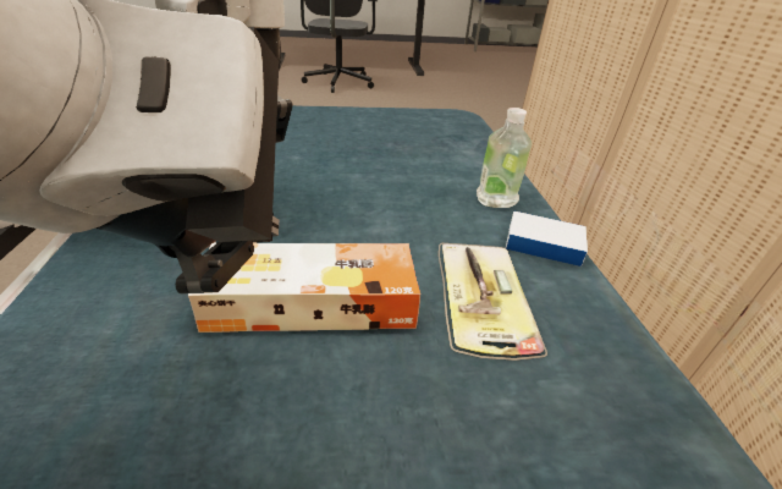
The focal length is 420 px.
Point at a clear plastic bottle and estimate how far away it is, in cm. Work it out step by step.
Position in the image: (500, 172)
Opposite edges: (484, 159), (525, 168)
Apparent size = sqrt((525 - 484)^2 + (168 - 159)^2) = 42 px
True size ≈ 6.3 cm
Distance = focal length * true size / apparent size = 420 * 6.3 / 42 = 63.0 cm
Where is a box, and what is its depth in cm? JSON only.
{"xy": [321, 280], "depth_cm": 43.3}
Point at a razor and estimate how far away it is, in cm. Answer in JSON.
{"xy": [485, 269], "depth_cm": 53.9}
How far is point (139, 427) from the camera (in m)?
0.35
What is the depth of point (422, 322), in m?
0.46
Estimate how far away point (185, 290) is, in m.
0.26
